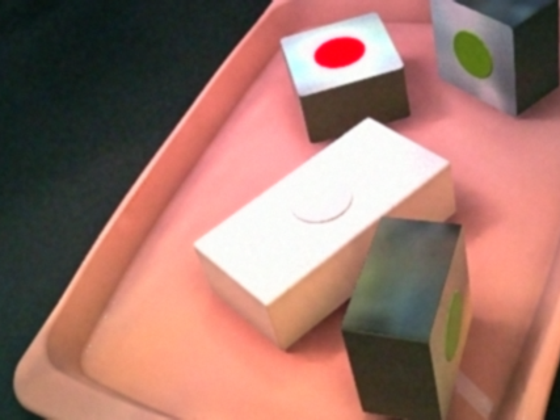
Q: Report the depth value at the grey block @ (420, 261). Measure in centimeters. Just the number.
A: 22.8
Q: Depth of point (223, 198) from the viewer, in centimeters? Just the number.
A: 31.8
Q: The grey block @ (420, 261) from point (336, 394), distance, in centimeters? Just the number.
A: 4.8
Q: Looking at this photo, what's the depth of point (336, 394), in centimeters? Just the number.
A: 25.1
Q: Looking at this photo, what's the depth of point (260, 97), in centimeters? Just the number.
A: 35.5
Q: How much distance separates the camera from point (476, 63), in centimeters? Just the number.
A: 31.5
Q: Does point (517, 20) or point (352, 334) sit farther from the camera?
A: point (517, 20)
